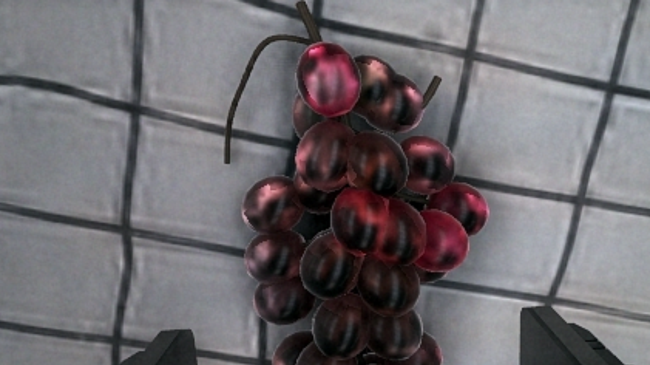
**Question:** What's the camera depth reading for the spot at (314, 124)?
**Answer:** 0.156 meters

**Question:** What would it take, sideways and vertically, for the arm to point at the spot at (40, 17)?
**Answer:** Left 0.092 meters and up 0.088 meters

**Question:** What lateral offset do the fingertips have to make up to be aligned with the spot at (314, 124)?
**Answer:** Left 0.012 meters

